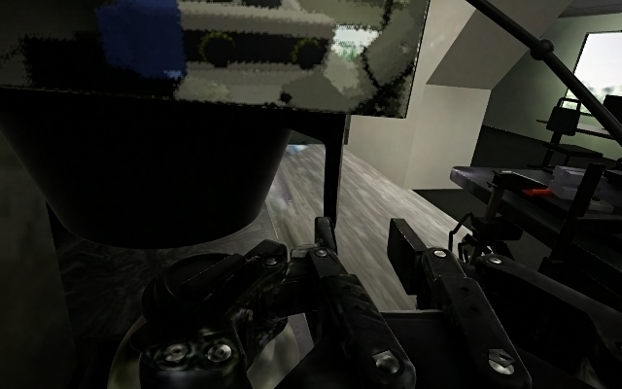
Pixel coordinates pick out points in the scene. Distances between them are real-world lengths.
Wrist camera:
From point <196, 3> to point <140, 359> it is 3.8 in.
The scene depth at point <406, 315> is 3.8 in.
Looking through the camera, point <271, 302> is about 4.6 in away.
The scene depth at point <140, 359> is 3.0 in.
